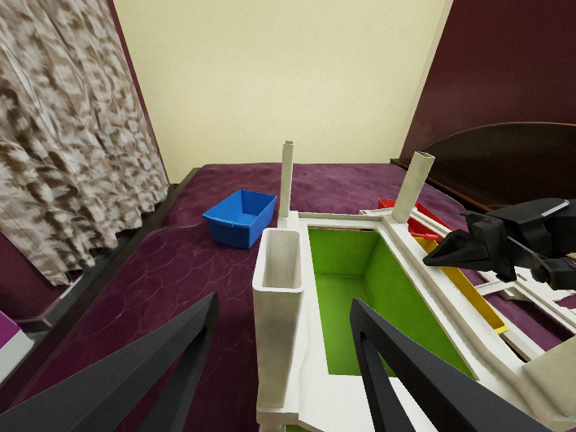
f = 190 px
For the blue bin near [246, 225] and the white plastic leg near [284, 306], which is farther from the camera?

the blue bin

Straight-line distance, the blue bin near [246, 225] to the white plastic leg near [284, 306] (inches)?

29.2 in

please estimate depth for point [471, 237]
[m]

0.295 m

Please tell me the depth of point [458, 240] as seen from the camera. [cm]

31.3 cm

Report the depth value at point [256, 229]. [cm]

90.7 cm

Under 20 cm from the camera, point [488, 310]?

nope

